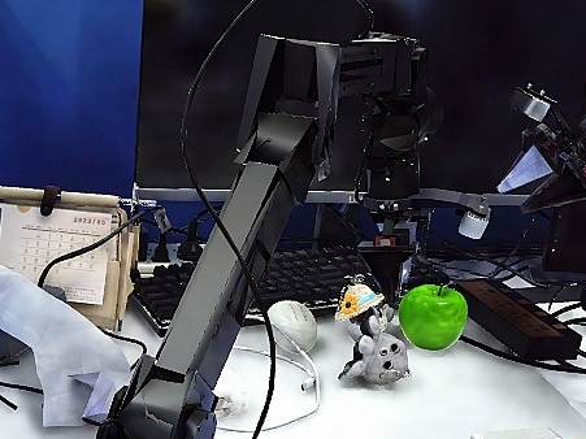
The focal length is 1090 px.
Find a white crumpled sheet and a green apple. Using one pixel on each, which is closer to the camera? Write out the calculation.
White crumpled sheet: at (47, 327), depth ≈ 117.9 cm
Green apple: at (422, 316), depth ≈ 132.5 cm
Comparison: 117.9 < 132.5
Closer: white crumpled sheet
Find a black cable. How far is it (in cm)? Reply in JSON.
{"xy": [498, 353], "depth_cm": 134.2}
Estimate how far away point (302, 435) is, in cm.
111.7
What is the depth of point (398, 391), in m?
1.234
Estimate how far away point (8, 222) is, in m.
1.334
